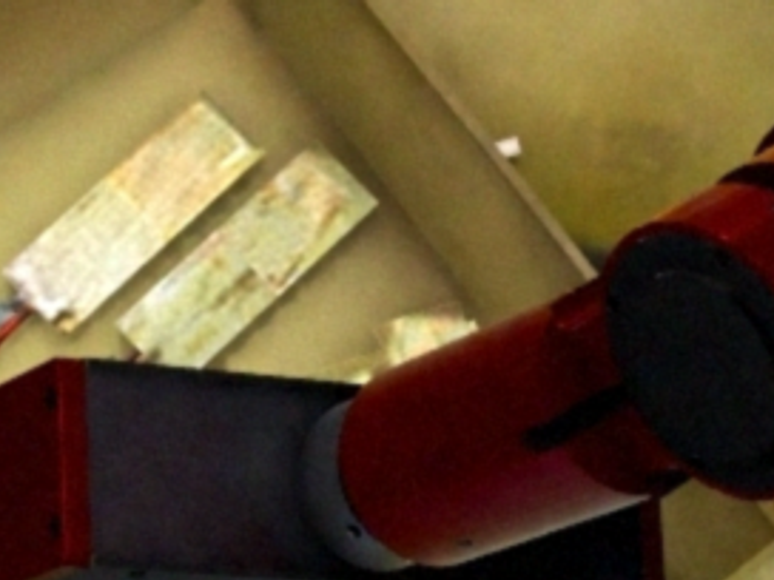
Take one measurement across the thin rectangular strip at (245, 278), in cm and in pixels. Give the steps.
Physical size ≈ 2.3 cm
Endpoints: (208, 237), (269, 304)
Size in pixels = √((269 - 208)² + (304 - 237)²) = 91 px
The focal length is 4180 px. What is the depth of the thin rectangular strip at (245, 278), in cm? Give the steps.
Depth = focal length × physical size / size in pixels = 4180 × 2.3 / 91 = 105.6 cm
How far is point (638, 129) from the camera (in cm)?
109.5
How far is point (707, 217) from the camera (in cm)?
75.7
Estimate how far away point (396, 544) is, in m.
0.85
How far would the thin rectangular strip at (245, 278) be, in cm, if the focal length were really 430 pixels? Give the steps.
Depth = focal length × physical size / size in pixels = 430 × 2.3 / 91 = 10.9 cm
